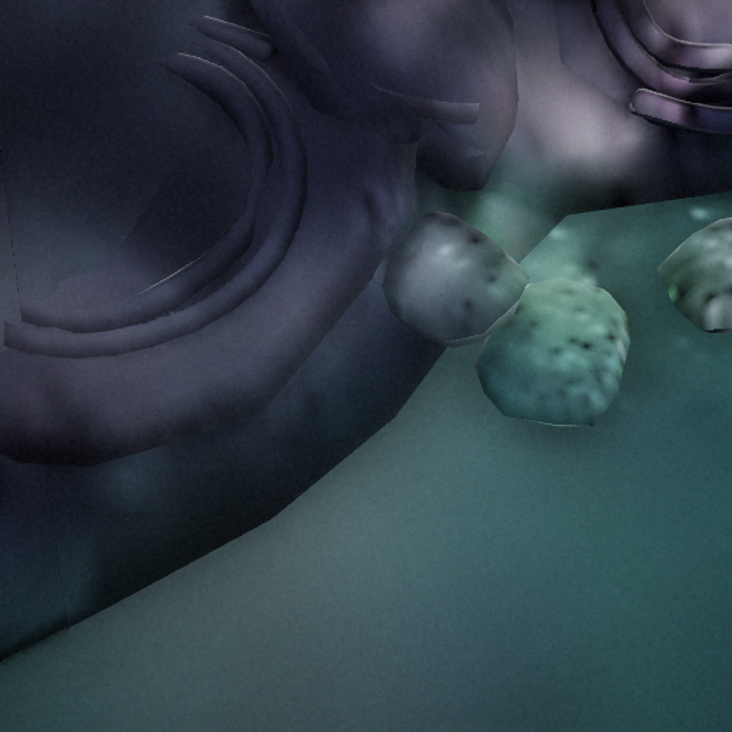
Between the spot at pixel <495, 66> and the spot at pixel <196, 443>, which is nearer the lens?
=> spot at pixel <196, 443>
Estimate the distance from the camera to the spot at pixel <177, 157>. Report lengths in m. Just the number.
=> 0.285
If you stretched a string from the spot at pixel <210, 399> straight to the spot at pixel <177, 157>, how long would it be (m)? Just the number.
=> 0.047
